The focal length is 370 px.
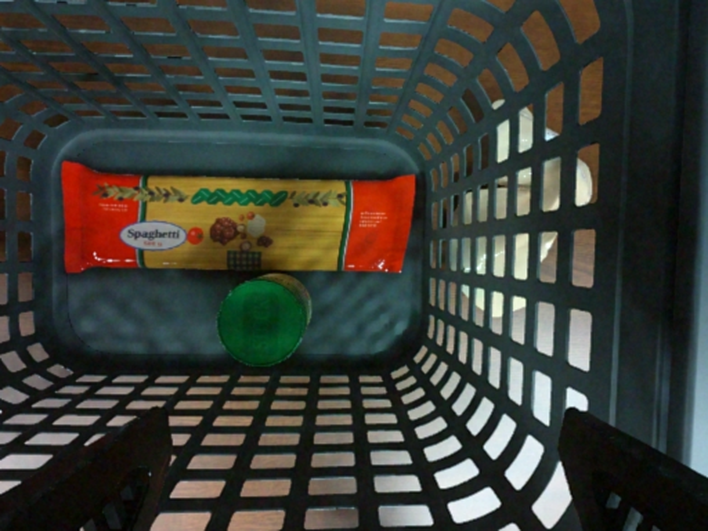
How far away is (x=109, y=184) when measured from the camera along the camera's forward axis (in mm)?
330

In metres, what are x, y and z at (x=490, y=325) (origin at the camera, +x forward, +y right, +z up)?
(0.232, 0.086, -0.038)

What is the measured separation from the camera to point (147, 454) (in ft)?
0.26

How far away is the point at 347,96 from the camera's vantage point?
1.247 feet

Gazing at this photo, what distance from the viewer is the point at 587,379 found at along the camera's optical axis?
0.499 ft

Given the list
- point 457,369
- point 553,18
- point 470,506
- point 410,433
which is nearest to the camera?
point 553,18

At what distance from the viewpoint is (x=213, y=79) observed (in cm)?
26.0

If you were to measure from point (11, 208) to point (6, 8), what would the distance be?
17.3 centimetres

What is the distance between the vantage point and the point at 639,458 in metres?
0.06

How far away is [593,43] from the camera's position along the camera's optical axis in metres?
0.15

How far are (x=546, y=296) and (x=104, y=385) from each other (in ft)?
1.13

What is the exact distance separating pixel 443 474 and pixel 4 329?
0.48 metres

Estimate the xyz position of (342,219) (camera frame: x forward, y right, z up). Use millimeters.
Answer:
(339, -11, 43)

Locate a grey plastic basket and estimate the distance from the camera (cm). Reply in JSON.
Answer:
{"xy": [657, 318], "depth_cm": 12.4}

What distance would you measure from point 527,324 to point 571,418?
0.376ft

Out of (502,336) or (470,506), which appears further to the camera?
(470,506)

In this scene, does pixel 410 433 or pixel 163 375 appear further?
pixel 163 375

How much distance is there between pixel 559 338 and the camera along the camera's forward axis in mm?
169
